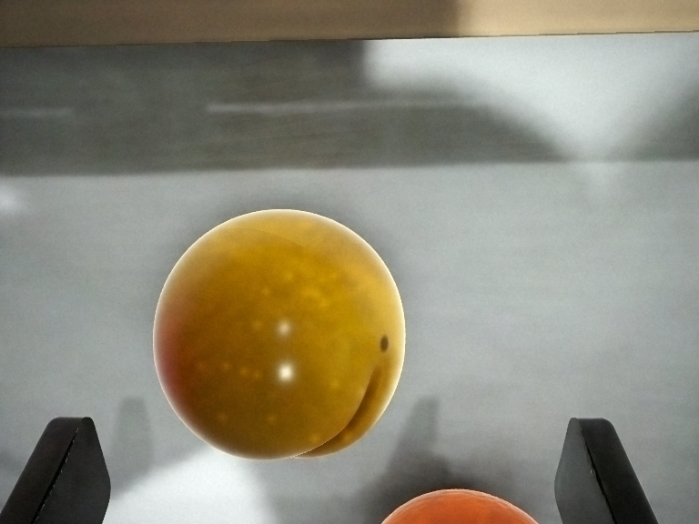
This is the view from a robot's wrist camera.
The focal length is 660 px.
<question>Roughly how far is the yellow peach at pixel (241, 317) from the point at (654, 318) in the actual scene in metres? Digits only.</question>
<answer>0.133</answer>
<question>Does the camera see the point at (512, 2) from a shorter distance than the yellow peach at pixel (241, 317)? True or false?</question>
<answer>true</answer>
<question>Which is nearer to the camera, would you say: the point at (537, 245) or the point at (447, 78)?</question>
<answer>point at (447, 78)</answer>
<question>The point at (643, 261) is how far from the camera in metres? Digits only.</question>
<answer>0.188</answer>
